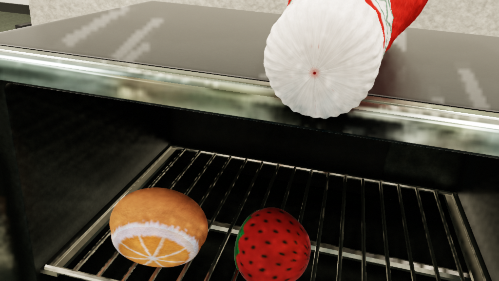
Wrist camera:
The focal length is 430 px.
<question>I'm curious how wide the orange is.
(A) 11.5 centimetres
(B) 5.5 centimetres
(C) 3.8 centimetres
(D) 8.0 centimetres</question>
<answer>B</answer>
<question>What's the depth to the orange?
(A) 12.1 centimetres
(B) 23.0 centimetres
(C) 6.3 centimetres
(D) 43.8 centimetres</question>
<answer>B</answer>
